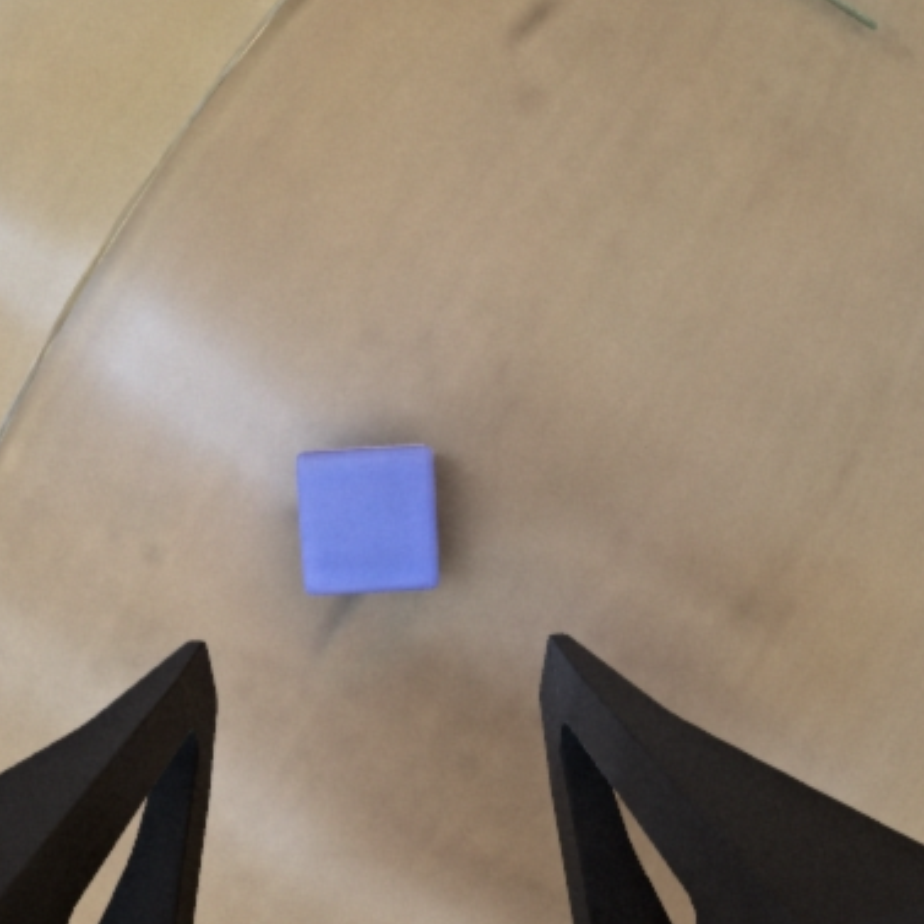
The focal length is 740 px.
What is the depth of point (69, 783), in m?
0.065
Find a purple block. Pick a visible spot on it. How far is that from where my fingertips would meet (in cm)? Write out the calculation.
Where the fingertips would meet: at (377, 668), depth ≈ 11.6 cm
Purple block: at (381, 528), depth ≈ 15.1 cm
Ahead = object depth − fingertip depth = 15.1 − 11.6 = 3.5 cm
Right of the fingertips ≈ 0.0 cm
Down from the fingertips ≈ -2.1 cm
Total distance = √(ahead² + right² + down²) = √(3.5² + 0.0² + (-2.1)²) = 4.1 cm
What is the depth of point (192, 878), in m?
0.096
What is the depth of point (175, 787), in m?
0.099
